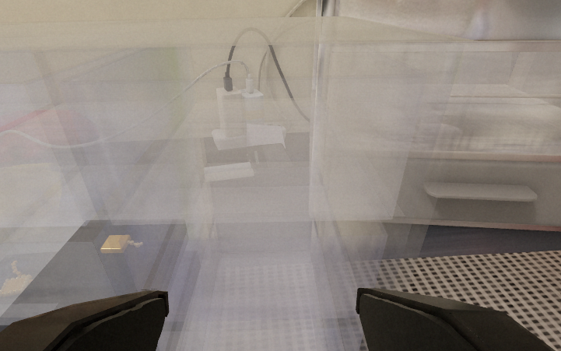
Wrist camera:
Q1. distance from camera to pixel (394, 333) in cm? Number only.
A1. 4.6

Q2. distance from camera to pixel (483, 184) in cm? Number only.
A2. 23.3

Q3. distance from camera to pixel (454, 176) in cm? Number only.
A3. 23.2

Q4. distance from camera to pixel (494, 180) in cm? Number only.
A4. 23.1

